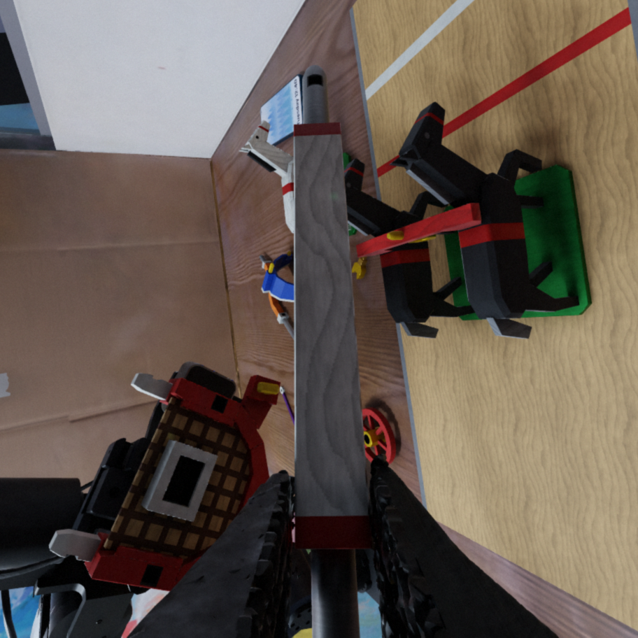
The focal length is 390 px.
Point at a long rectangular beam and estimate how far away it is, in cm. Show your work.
Position in the image: (322, 377)
Edges: (294, 351), (357, 351)
Size in the image = 357 - 294 = 63 px
Physical size ≈ 1.6 cm
Distance = focal length · physical size / size in the image = 390 · 1.6 / 63 = 9.9 cm
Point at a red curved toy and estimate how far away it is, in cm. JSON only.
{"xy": [252, 400], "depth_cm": 20.4}
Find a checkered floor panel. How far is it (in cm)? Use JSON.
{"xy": [162, 503], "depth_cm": 16.4}
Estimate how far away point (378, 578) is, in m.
0.082
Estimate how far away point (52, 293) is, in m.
0.884
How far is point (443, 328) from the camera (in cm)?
38.0
